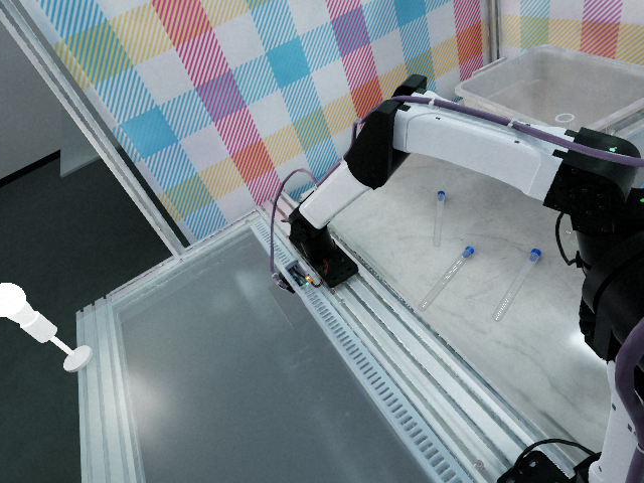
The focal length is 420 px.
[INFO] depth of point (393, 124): 19.2 inches
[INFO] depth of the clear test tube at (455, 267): 29.7 inches
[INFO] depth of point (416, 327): 27.8 inches
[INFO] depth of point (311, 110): 42.1 inches
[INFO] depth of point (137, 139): 36.2 inches
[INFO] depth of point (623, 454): 10.2 inches
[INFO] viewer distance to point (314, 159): 45.0 inches
